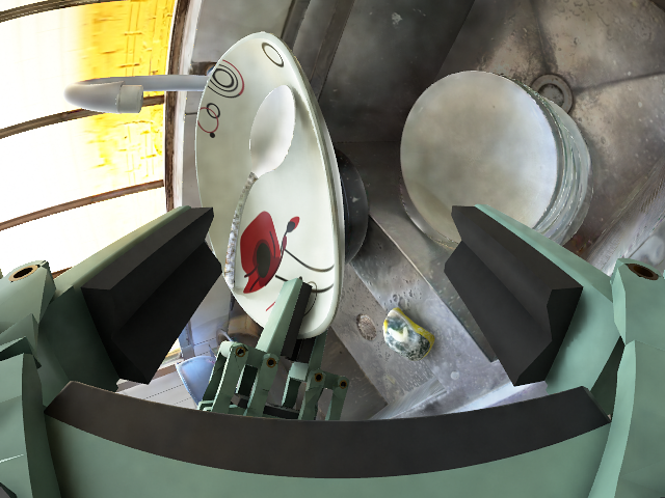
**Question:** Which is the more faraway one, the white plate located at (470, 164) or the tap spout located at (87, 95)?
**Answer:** the white plate

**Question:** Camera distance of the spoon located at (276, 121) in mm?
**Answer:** 192 mm

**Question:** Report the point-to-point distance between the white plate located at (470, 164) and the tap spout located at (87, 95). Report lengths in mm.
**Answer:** 479 mm

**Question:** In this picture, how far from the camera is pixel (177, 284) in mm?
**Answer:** 70 mm

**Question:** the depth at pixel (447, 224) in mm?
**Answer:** 492 mm

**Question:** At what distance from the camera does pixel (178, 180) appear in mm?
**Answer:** 545 mm

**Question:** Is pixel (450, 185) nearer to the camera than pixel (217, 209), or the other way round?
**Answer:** pixel (217, 209)

